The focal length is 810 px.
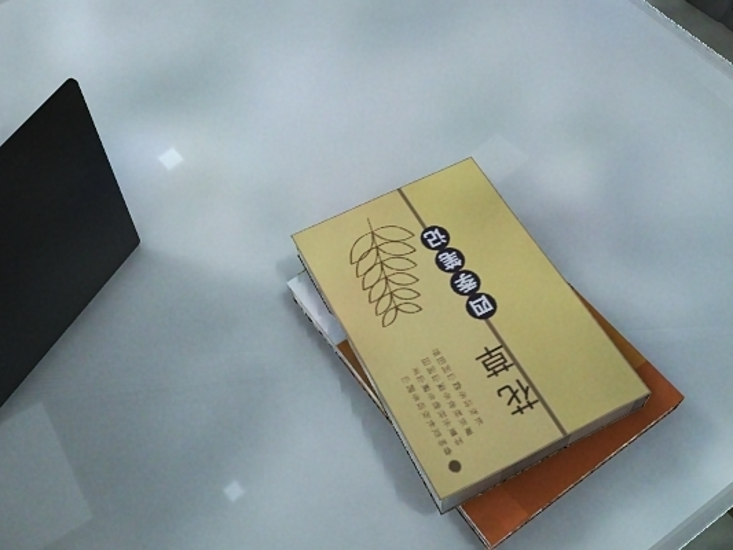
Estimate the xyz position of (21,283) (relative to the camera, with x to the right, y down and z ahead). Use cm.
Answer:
(-21.7, 0.6, 50.3)

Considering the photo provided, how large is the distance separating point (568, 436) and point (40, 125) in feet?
1.134

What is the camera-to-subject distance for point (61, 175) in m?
0.479

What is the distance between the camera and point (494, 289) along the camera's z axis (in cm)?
51.7

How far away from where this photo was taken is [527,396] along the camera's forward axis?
0.477m

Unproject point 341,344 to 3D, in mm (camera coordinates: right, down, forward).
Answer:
(-16, 46, 537)

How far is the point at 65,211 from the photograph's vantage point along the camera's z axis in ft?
1.653

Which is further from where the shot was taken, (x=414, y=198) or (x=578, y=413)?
(x=414, y=198)

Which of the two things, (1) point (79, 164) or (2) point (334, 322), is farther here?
(2) point (334, 322)

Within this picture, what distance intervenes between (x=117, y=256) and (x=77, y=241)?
0.064m

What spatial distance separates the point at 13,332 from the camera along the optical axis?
0.524 metres

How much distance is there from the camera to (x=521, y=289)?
0.516 metres

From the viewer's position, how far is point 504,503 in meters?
0.478

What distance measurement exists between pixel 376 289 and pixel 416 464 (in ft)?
0.368

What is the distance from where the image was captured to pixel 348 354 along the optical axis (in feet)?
1.749

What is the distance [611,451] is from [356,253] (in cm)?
20.0

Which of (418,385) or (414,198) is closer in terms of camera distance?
(418,385)

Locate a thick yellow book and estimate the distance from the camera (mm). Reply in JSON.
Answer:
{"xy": [440, 285], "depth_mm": 520}
